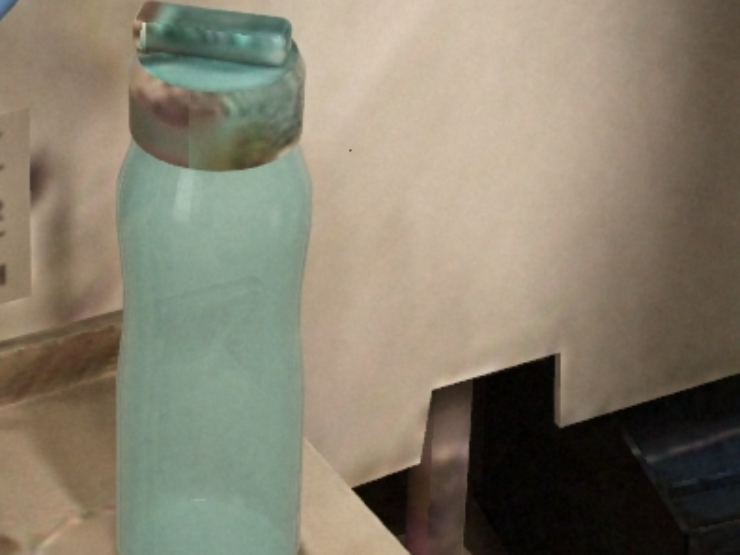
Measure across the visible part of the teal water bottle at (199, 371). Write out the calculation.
Actual size ≈ 7.1 cm
Edges: (116, 370), (304, 374)
Apparent size = √((304 - 116)² + (374 - 370)²) = 188 px
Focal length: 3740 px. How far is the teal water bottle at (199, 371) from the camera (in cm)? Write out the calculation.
Depth = focal length · actual size / apparent size = 3740 · 7.1 / 188 = 141.2 cm
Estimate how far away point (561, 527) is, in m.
1.954
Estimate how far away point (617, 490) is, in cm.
185.4
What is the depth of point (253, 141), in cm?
132.6
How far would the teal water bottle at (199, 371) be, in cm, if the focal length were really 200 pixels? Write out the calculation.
Depth = focal length · actual size / apparent size = 200 · 7.1 / 188 = 7.6 cm
